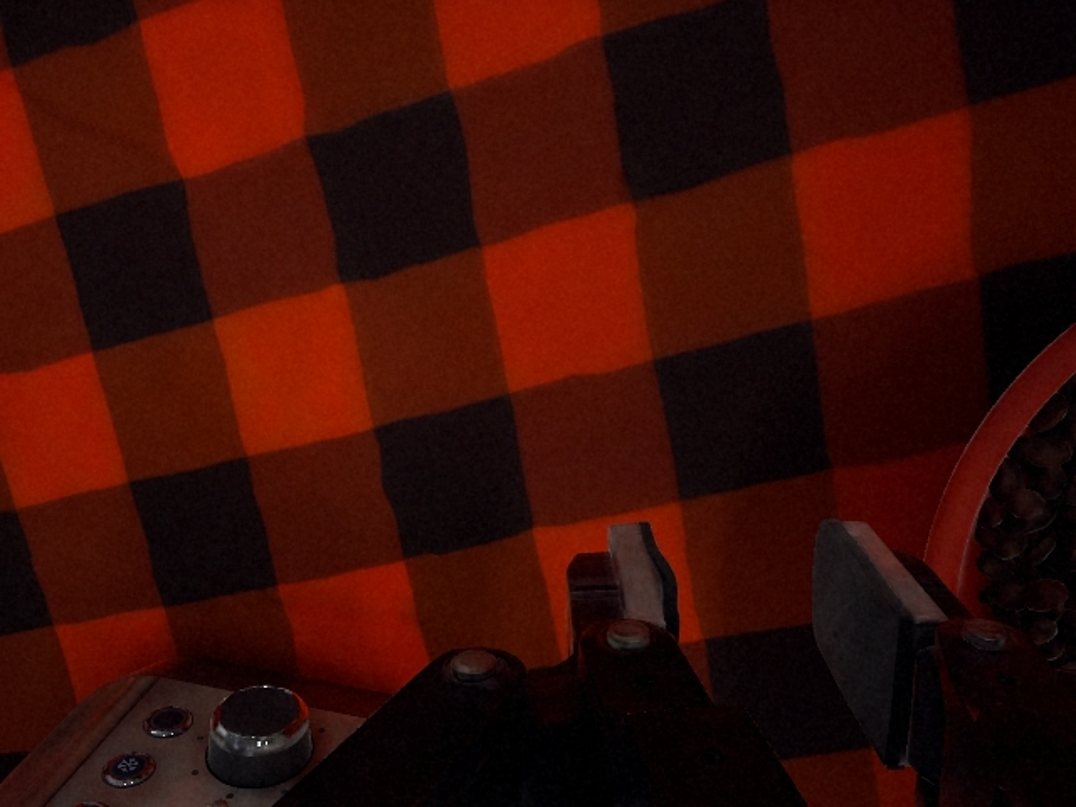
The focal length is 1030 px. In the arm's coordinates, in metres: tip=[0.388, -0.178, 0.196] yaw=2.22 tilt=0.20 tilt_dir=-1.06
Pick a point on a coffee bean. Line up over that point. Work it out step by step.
Coffee bean: at (1044, 590)
Spot straight below the gripper: (735, 413)
Error right in the picture ≈ 0.071 m
Error up in the picture ≈ -0.030 m
Picture right, in the arm's axes = (cos(yaw), sin(yaw)) = (cos(2.22), sin(2.22)) = (-0.605, 0.797)
Picture up, in the arm's axes = (-sin(yaw), cos(yaw)) = (-0.797, -0.605)
Move = error right · picture right + error up · picture up = 0.071 · (-0.605, 0.797) + (-0.030) · (-0.797, -0.605) = (-0.019, 0.075) m
Target = tip + move = (0.388, -0.178) + (-0.019, 0.075) = (0.369, -0.103) m
Distance to move = √((-0.019)² + 0.075²) = 0.077 m
Already lined up (within 0.02 m)? 0.077 ≥ 0.02, so no
